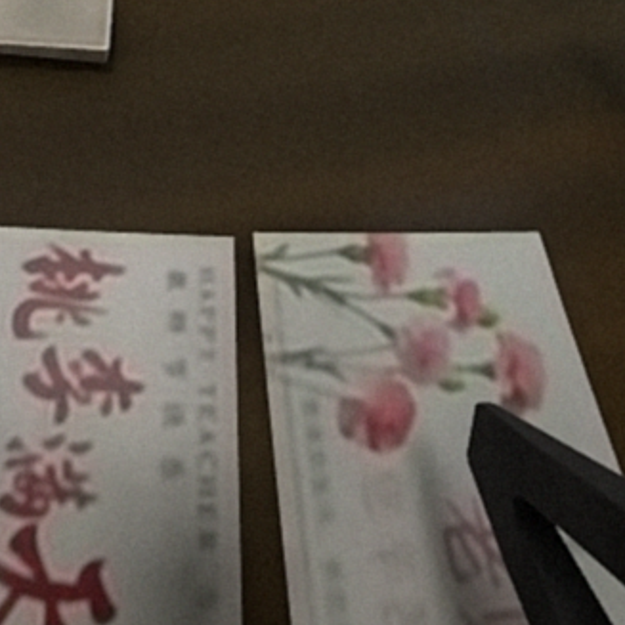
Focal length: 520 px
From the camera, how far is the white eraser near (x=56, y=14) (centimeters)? About 13.1 cm.
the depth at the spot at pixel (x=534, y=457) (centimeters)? I'd estimate 9.7 cm.
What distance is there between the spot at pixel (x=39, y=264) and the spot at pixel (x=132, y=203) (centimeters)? It's about 3.1 cm.
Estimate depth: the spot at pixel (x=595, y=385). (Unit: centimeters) It's 17.6 cm away.
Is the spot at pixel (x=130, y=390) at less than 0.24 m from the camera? Yes
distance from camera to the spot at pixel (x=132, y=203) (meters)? 0.140 m.
